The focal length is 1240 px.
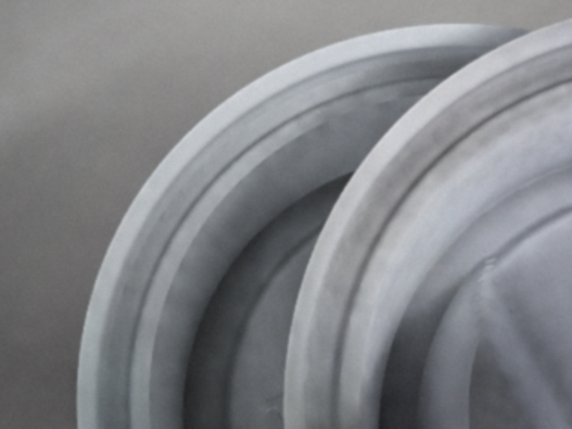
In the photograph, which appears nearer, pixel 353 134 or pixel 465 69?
pixel 465 69

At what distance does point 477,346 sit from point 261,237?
4.4cm

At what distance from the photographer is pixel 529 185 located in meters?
0.150

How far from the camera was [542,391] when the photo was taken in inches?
5.38

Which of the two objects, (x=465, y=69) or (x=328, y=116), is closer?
(x=465, y=69)

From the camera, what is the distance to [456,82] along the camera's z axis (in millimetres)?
136

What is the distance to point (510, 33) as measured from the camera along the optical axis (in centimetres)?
15.8

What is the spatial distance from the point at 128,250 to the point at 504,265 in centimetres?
4.5

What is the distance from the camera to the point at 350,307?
131mm

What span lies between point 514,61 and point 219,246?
4.6cm

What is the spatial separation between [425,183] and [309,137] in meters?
0.028

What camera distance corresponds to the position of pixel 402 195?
0.136 metres

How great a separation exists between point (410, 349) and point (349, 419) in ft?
0.064

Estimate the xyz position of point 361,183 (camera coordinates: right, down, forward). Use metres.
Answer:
(0.008, -0.003, 0.132)

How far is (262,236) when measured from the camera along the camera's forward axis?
16.8cm

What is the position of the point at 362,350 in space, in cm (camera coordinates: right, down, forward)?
(0.8, 1.4, 12.9)

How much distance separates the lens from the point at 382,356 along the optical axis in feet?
0.456

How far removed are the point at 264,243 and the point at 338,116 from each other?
0.021m

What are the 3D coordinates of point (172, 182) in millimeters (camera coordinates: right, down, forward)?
(-14, -4, 154)

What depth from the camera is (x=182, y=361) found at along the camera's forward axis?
0.159 metres
